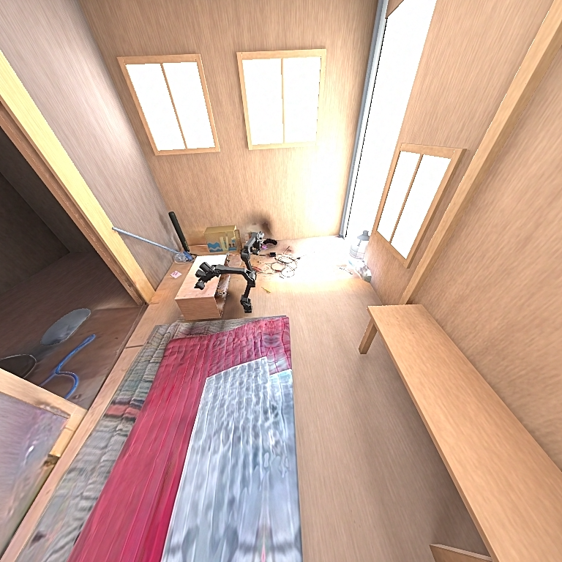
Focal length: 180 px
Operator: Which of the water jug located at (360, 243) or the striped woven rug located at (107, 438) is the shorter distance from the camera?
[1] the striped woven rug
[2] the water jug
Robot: 1
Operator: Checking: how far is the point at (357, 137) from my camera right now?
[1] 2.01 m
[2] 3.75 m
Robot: 1
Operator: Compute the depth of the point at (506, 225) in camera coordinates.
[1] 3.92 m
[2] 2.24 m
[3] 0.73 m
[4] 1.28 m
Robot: 3
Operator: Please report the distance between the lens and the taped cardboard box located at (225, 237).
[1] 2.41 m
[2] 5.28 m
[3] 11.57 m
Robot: 1
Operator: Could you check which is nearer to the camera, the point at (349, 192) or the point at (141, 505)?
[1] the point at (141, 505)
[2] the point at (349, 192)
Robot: 1
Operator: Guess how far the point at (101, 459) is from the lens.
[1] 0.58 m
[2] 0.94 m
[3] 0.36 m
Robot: 2
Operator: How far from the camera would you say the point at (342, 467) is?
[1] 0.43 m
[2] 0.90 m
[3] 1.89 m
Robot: 2
